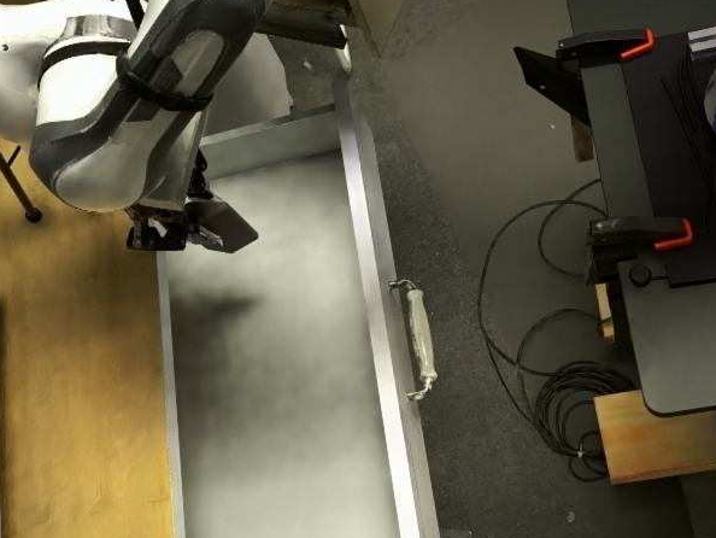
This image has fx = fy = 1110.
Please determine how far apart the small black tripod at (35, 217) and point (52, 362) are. 17.4 centimetres
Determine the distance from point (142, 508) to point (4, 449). 17.4 centimetres
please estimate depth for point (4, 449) 114.1 centimetres
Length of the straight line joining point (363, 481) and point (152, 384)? 24.4 centimetres
